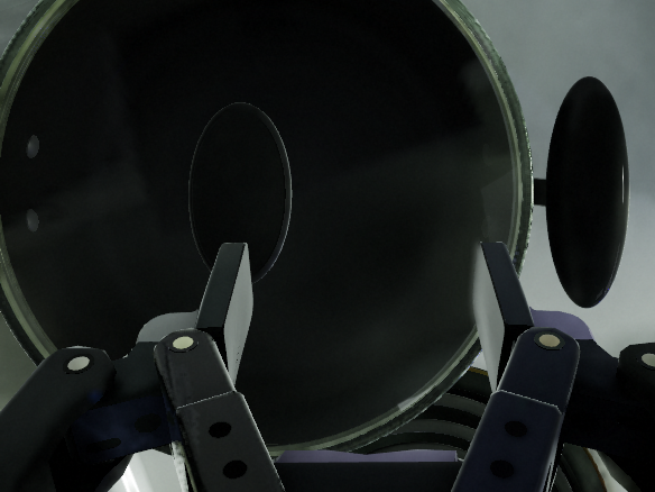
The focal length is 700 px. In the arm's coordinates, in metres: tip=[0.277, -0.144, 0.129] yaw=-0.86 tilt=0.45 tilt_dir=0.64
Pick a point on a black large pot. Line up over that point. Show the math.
Black large pot: at (596, 230)
Going straight down, the gripper lands at: (355, 238)
Error right in the picture ≈ 0.102 m
Error up in the picture ≈ 0.001 m
Picture right, in the arm's axes = (cos(yaw), sin(yaw)) = (cos(-0.86), sin(-0.86)) = (0.652, -0.758)
Picture up, in the arm's axes = (-sin(yaw), cos(yaw)) = (0.758, 0.652)
Move = error right × picture right + error up × picture up = 0.102 × (0.652, -0.758) + 0.001 × (0.758, 0.652) = (0.067, -0.077) m
New position = tip + move = (0.277, -0.144) + (0.067, -0.077) = (0.344, -0.221) m
Distance to move = √(0.067² + (-0.077)²) = 0.102 m
Lined up before moving (within 0.02 m)? 0.102 ≥ 0.02, so no
